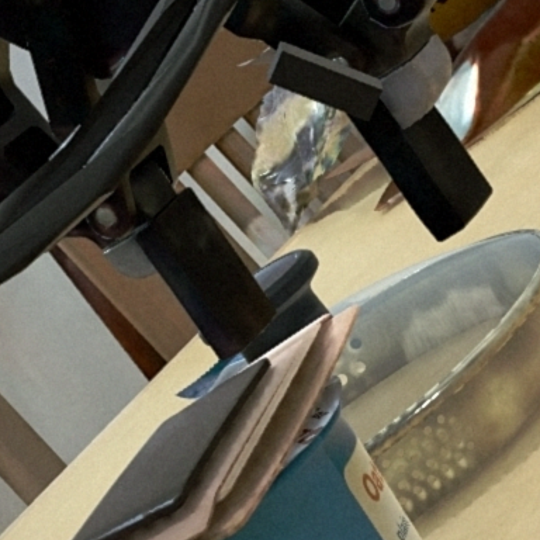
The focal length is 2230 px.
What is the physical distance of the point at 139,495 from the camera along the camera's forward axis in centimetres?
60.8

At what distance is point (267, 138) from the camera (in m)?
1.403

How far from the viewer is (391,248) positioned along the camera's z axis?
1182mm

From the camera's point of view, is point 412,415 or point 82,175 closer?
point 82,175

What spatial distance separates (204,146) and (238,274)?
1.183 metres

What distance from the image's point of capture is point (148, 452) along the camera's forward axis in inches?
25.39

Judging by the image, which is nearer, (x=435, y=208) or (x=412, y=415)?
(x=435, y=208)

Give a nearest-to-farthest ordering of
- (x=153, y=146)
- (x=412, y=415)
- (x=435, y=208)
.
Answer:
1. (x=435, y=208)
2. (x=153, y=146)
3. (x=412, y=415)

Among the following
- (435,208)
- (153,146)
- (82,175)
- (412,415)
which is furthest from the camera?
(412,415)

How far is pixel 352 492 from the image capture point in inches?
24.34

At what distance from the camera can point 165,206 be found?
52.1cm

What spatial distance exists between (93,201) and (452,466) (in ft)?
1.415

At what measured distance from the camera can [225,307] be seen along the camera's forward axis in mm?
519

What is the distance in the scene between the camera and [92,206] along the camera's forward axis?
35.2cm

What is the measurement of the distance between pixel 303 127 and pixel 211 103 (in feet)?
1.229

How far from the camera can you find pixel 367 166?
1451mm

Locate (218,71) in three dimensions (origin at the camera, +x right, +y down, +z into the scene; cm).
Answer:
(-4.0, -15.7, 175.6)

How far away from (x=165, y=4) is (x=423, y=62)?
0.407 feet

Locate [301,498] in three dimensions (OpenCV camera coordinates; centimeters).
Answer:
(0.9, 6.2, 60.6)

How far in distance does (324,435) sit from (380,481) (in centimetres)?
3.1

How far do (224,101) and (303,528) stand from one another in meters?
1.156

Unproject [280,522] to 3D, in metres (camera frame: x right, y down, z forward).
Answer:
(0.003, 0.068, 0.603)
